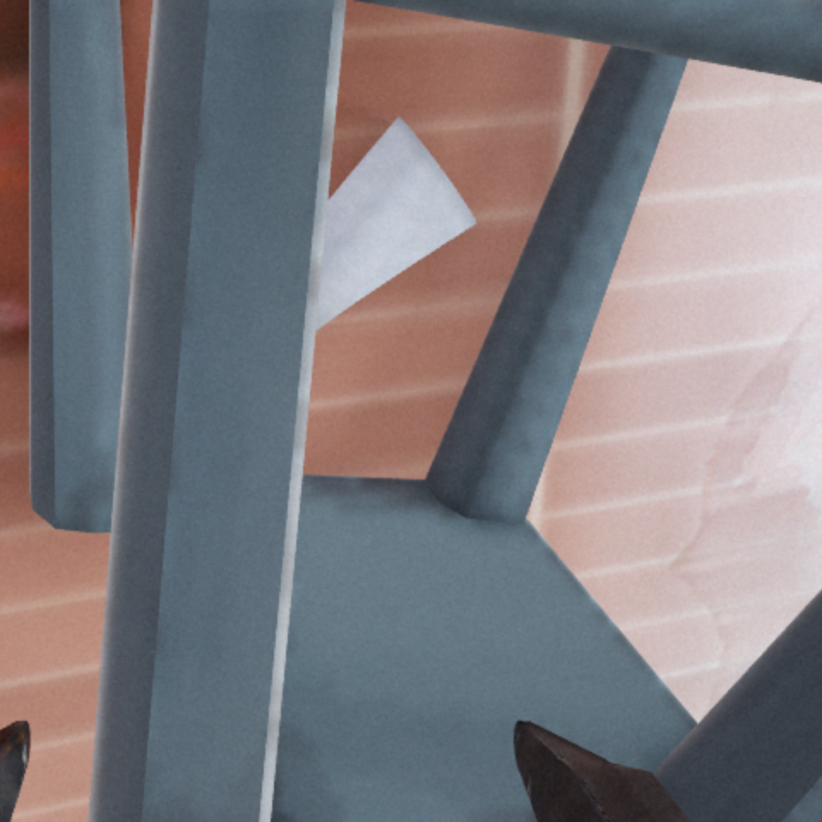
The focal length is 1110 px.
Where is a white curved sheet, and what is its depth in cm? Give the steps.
Position in the image: (420, 208)
Endpoints: (338, 188), (396, 275)
Size in the image = √((396 − 338)² + (275 − 188)²) = 105 px
True size ≈ 4.3 cm
Distance = focal length × true size / size in the image = 1110 × 4.3 / 105 = 45.5 cm
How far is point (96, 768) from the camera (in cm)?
26.9
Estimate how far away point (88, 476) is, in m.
0.436
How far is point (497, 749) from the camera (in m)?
0.361
